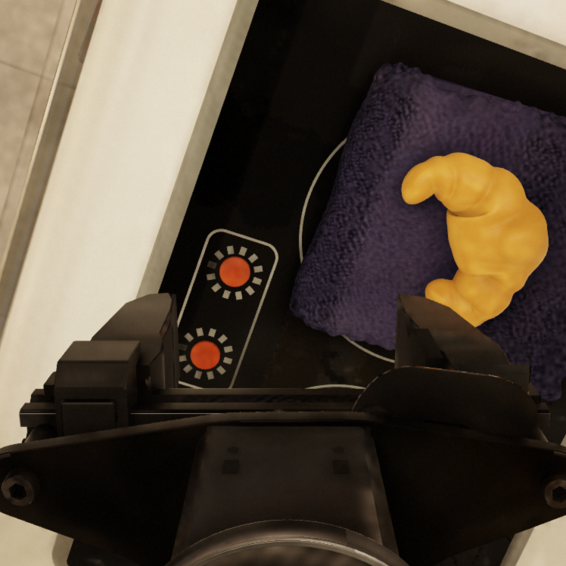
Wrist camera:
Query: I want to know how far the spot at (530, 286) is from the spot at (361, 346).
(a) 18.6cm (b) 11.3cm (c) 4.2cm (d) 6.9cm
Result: d
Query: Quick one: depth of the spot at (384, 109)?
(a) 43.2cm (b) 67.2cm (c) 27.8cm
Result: c
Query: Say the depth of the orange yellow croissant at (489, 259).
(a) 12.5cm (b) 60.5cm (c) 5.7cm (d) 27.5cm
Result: d
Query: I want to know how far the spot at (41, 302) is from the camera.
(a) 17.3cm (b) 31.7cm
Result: b
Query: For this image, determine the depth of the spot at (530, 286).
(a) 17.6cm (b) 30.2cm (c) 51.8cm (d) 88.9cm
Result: b
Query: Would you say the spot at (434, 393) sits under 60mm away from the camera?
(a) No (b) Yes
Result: a
